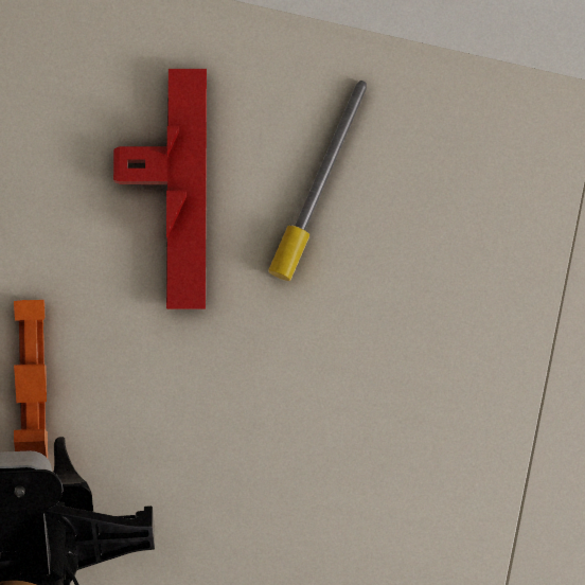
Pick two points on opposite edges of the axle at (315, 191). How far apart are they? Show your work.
Actual span ≈ 14.9 cm
Endpoints: (278, 277), (363, 81)
Span in the image = √((363 - 278)² + (277 - 81)²) = 214 px
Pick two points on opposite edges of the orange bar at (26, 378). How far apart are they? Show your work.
Actual span ≈ 2.1 cm
Endpoints: (14, 378), (46, 378)
Span in the image = 46 - 14 = 32 px
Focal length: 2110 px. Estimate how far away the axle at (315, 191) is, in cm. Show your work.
Distance from the camera = focal length × actual span / span in the image = 2110 × 14.9 / 214 = 146.9 cm
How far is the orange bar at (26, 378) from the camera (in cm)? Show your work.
Distance from the camera = focal length × actual span / span in the image = 2110 × 2.1 / 32 = 138.5 cm
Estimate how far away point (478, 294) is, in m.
1.428
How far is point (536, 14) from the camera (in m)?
1.341
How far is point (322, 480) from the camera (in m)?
1.405
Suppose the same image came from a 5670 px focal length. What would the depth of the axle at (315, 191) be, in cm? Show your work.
Distance from the camera = focal length × actual span / span in the image = 5670 × 14.9 / 214 = 394.8 cm
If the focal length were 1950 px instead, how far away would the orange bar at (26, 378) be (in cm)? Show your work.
Distance from the camera = focal length × actual span / span in the image = 1950 × 2.1 / 32 = 128.0 cm
